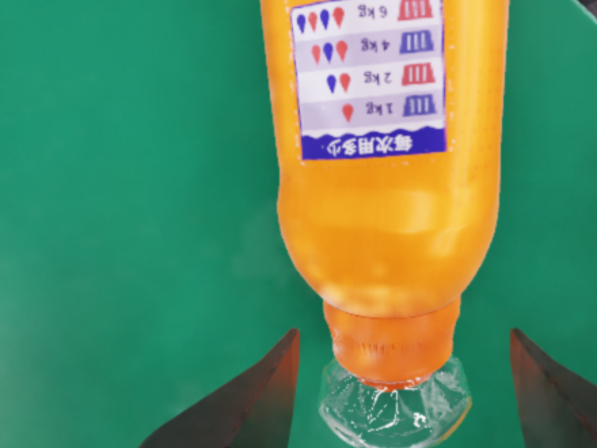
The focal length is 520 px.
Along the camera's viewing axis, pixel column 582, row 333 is 22.5 cm out.
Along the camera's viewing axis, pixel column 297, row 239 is 18.4 cm out.
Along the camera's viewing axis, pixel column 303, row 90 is 17.4 cm out.
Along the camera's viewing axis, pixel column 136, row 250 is 29.0 cm out.
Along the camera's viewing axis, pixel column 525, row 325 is 23.3 cm out.
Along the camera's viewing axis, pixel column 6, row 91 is 28.4 cm out.
